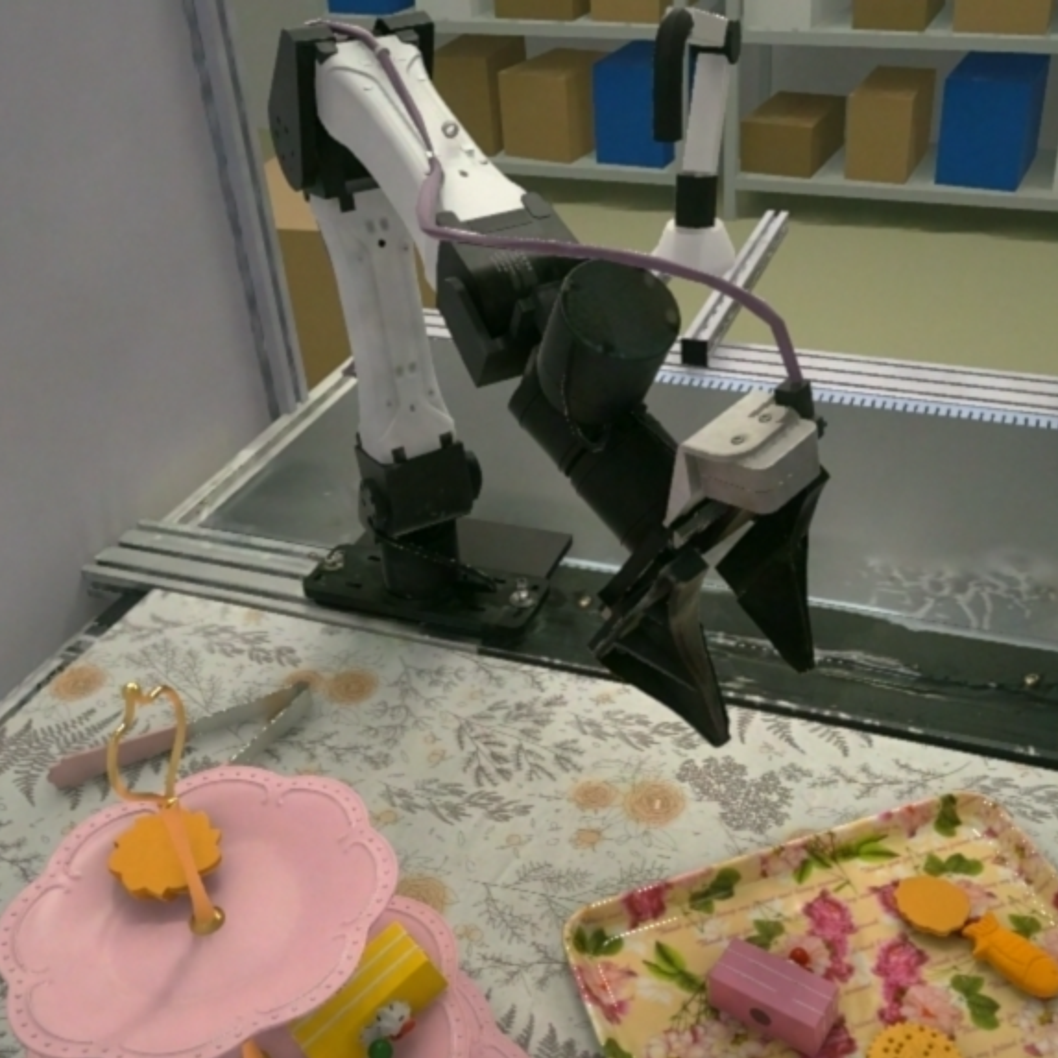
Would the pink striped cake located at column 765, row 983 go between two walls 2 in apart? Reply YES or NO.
NO.
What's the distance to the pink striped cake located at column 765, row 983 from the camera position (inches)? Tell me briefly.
I'd say 26.7 in.
